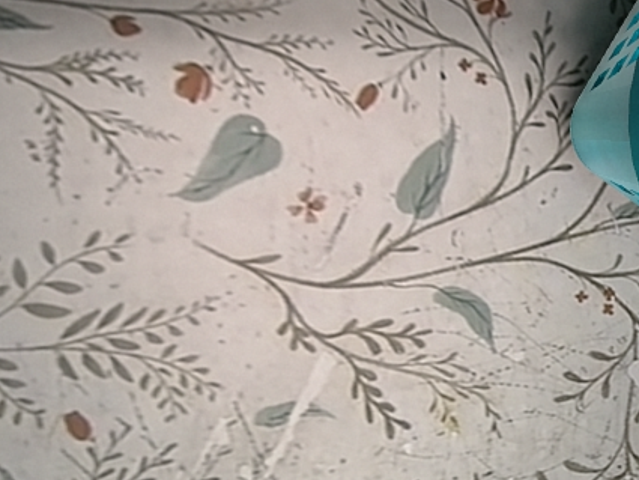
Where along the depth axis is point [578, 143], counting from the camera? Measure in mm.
Depth: 255 mm.
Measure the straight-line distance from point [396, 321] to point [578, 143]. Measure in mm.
Best guess: 78 mm.
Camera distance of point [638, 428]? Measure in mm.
It's 284 mm away.
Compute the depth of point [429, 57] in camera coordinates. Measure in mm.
Close to 259 mm.
